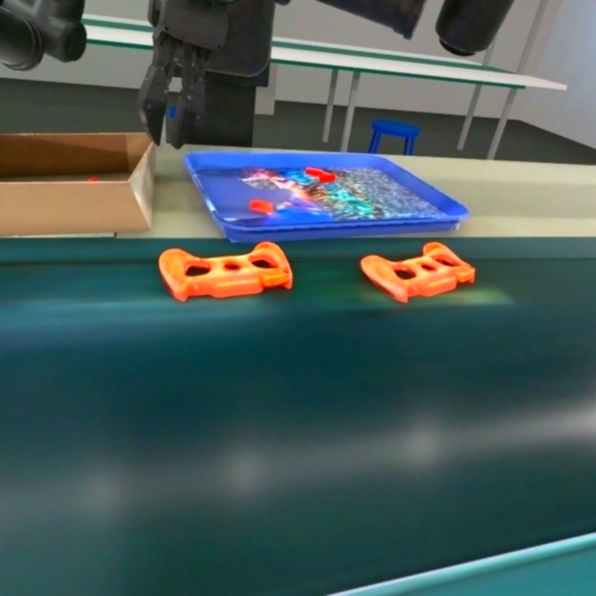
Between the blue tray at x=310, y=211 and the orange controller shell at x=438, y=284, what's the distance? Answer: roughly 26 cm
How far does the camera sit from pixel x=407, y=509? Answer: Close to 30 cm.
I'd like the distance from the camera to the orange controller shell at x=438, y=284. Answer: It's 54 cm away.
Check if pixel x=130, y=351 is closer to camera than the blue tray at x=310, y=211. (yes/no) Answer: Yes.
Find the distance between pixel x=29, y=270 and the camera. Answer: Depth: 49 cm.
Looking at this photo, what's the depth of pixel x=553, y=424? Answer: It's roughly 39 cm from the lens.
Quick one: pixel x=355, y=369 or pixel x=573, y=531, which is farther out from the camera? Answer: Pixel x=355, y=369 is further away.
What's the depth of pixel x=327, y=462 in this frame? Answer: It's about 33 cm away.
